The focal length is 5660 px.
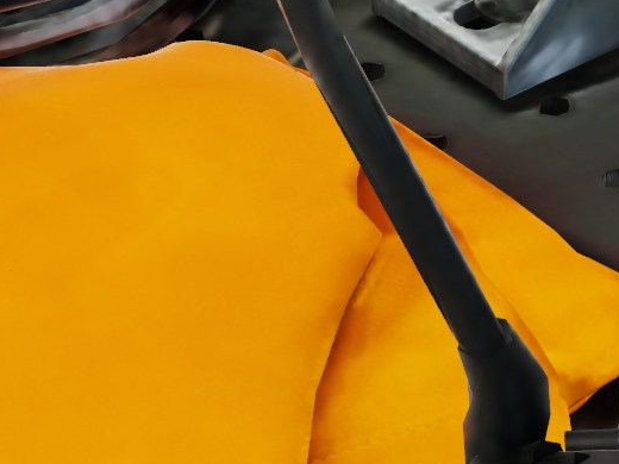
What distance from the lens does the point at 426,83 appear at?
1047 mm

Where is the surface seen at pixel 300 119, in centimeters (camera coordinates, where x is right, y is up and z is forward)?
(-0.2, 2.0, 100.5)

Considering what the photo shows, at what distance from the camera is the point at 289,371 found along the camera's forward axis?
960 millimetres

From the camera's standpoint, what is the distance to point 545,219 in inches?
39.89

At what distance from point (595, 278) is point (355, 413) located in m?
0.05

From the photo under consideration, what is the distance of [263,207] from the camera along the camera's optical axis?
0.99m

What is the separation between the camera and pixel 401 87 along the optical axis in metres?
1.05

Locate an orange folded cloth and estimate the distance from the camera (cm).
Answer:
[12, 344], 96.1 cm

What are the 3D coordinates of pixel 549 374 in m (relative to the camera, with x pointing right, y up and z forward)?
(0.041, -0.024, 0.970)

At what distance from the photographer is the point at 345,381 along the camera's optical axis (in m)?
0.97

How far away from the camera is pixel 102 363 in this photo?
0.96 meters

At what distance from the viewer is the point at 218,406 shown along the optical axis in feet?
3.13
